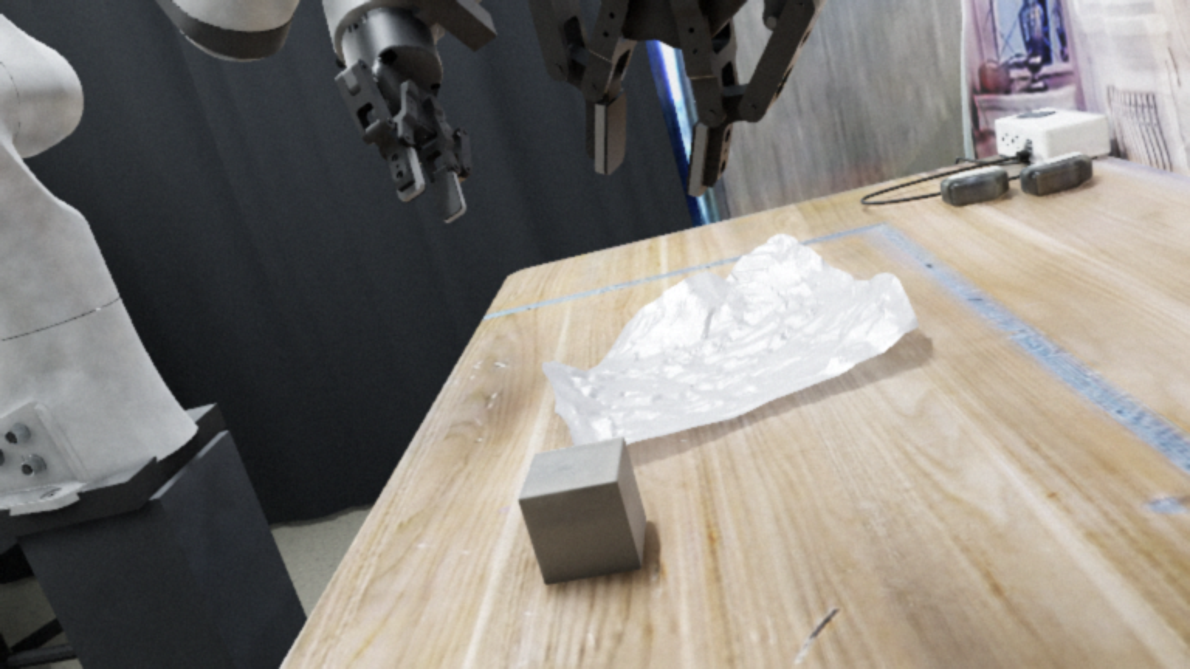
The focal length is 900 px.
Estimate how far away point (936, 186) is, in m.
1.09
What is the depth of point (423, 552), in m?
0.55
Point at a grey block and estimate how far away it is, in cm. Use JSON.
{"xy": [583, 494], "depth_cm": 45.7}
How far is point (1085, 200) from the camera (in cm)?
87.9
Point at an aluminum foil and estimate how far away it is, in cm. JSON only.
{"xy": [769, 315], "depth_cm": 75.0}
